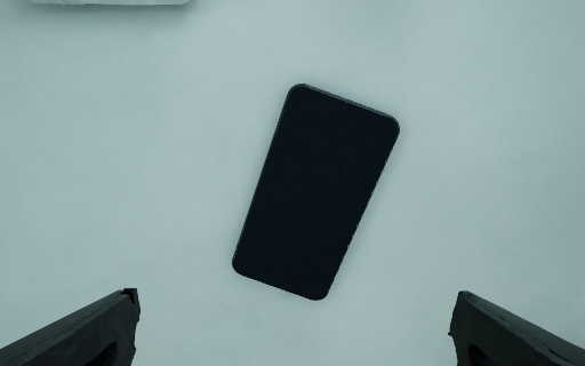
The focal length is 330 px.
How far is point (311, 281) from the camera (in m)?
0.256
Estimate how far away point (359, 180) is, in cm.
23.1
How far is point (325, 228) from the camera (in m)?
0.243
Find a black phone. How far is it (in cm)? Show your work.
Location: (303, 214)
Opposite edges: (279, 288), (348, 99)
Size in pixels = √((348 − 279)² + (288 − 99)²) = 201 px
Physical size ≈ 14.9 cm
Depth = focal length × physical size / size in pixels = 330 × 14.9 / 201 = 24.5 cm
